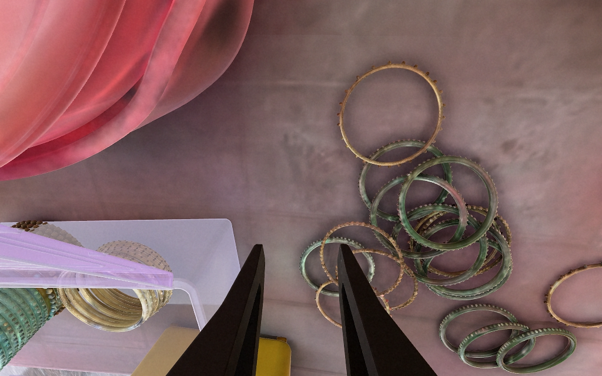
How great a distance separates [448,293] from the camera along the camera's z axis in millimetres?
182

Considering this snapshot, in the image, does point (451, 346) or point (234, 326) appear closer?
point (234, 326)

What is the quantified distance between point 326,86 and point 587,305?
0.770ft

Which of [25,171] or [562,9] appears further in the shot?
[562,9]

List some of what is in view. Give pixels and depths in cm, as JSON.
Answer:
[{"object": "pink container", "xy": [215, 37], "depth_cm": 8.0}, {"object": "green bangle", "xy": [28, 297], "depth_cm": 18.0}]

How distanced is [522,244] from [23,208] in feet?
1.187

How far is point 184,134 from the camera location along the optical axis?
17.7cm

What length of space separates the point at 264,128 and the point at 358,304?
0.119 meters

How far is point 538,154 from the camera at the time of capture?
0.156 metres

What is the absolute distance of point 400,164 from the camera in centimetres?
16.0

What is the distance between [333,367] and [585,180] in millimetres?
239

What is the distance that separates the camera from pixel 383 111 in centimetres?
15.7

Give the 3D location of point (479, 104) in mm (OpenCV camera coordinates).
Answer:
(97, -45, 149)

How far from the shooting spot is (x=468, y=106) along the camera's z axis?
15.0 centimetres

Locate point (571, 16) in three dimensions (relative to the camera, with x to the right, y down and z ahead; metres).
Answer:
(0.126, -0.080, 0.129)

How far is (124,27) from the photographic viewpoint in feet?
0.171

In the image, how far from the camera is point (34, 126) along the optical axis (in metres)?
0.049

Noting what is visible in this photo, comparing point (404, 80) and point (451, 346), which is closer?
point (404, 80)
